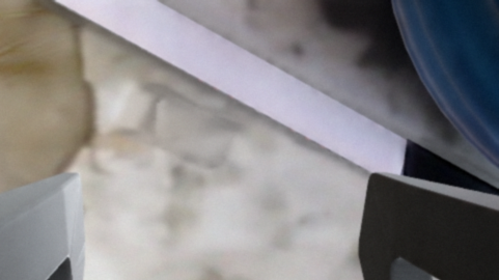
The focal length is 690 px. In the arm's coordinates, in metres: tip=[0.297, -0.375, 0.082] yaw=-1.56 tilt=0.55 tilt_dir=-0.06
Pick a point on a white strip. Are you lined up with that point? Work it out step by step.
White strip: pixel (195, 55)
Going straight down, the gripper lands at: (173, 217)
Error right in the picture ≈ 0.009 m
Error up in the picture ≈ 0.059 m
Picture right, in the arm's axes = (cos(yaw), sin(yaw)) = (cos(-1.56), sin(-1.56)) = (0.011, -1.000)
Picture up, in the arm's axes = (-sin(yaw), cos(yaw)) = (1.000, 0.011)
Move = error right × picture right + error up × picture up = 0.009 × (0.011, -1.000) + 0.059 × (1.000, 0.011) = (0.059, -0.008) m
New position = tip + move = (0.297, -0.375) + (0.059, -0.008) = (0.356, -0.383) m
Distance to move = √(0.059² + (-0.008)²) = 0.060 m
Lined up (within 0.02 m)? 0.060 ≥ 0.02, so no
